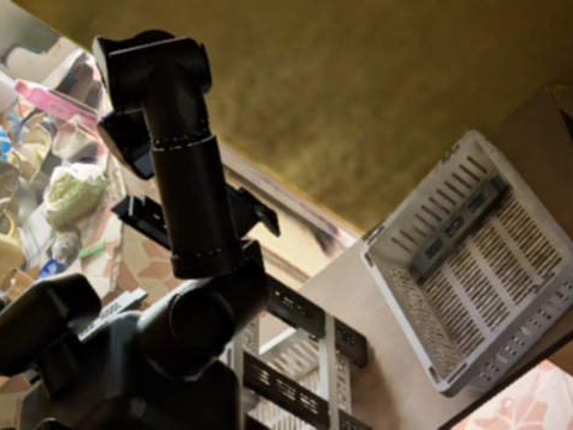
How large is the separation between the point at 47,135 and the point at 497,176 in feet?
4.394

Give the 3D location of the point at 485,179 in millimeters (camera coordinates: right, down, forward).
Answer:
(328, -58, 2617)

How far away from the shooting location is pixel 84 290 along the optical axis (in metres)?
2.080

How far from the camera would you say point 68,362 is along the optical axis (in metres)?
2.052

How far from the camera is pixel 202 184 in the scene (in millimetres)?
1929

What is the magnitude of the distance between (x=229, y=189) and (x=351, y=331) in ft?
1.391

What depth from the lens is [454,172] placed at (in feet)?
8.533

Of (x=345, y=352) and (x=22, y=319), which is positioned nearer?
(x=22, y=319)

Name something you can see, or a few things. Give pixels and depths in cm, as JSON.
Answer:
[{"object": "white basket", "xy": [550, 284], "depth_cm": 225.9}]

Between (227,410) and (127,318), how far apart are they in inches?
6.94

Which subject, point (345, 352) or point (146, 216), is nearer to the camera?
point (146, 216)

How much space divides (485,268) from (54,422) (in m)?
0.879

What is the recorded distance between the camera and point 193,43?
77.00 inches

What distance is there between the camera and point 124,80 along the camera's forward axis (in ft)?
6.333

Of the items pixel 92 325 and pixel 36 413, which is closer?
pixel 36 413

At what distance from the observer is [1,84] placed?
12.542 feet

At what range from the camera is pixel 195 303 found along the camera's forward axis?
194.1 centimetres

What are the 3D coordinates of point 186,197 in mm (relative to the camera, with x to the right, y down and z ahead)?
(-121, -21, 1930)
